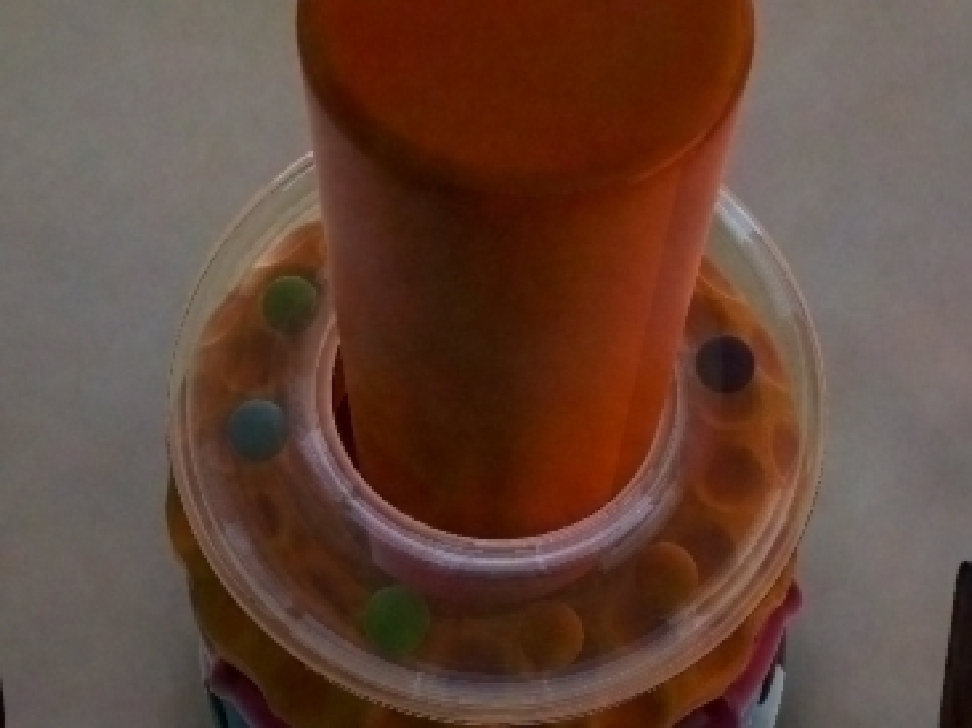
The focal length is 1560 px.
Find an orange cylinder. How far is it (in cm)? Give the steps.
Location: (540, 298)
Endpoints: (321, 215), (727, 157)
Span in pixels = √((727 - 321)² + (215 - 157)²) = 410 px
Real span ≈ 3.8 cm
Depth = focal length × real span / span in pixels = 1560 × 3.8 / 410 = 14.5 cm
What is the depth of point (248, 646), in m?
0.198
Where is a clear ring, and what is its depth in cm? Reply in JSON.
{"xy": [726, 431], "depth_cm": 18.5}
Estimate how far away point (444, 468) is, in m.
0.175
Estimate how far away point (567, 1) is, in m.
0.133
